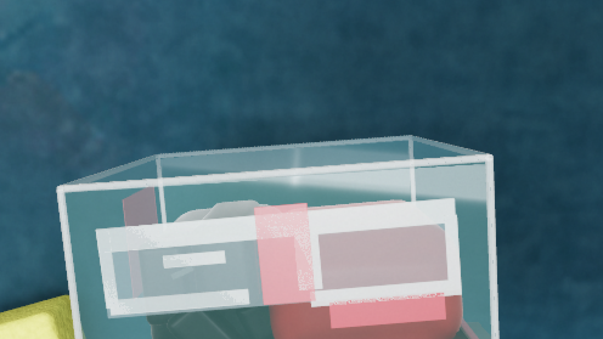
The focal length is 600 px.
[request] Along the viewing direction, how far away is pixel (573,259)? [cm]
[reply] 25.3
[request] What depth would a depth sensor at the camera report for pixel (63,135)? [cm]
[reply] 24.0
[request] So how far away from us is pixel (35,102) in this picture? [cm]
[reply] 23.9
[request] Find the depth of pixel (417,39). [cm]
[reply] 24.2
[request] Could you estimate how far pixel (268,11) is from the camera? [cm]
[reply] 23.9
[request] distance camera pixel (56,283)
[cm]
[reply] 24.6
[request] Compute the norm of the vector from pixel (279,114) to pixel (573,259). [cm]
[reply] 13.6
